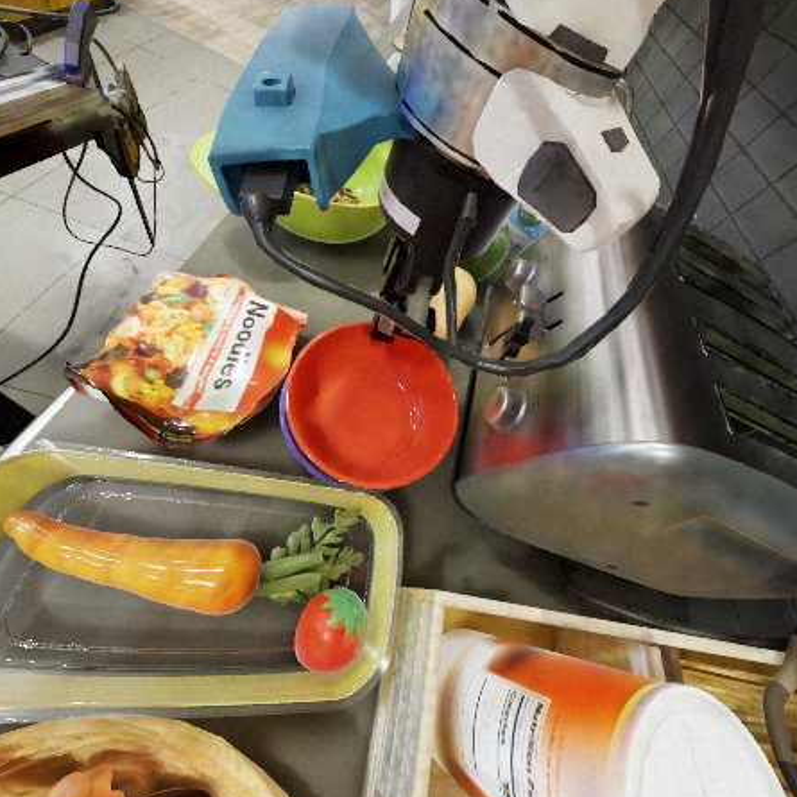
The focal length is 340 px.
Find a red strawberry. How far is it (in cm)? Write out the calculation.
Pixel: (334, 609)
Endpoints: (301, 615), (363, 646)
Span in pixels = sqrt((363 - 301)^2 + (646 - 615)^2) = 69 px
Real span: about 4.4 cm
Distance = focal length * real span / span in pixels = 340 * 4.4 / 69 = 21.7 cm
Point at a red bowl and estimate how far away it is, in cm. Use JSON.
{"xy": [403, 394], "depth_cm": 33.5}
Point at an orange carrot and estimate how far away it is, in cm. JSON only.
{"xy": [224, 568], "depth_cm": 21.0}
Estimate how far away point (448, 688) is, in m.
0.210
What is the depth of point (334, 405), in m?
0.305
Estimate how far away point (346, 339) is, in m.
0.306
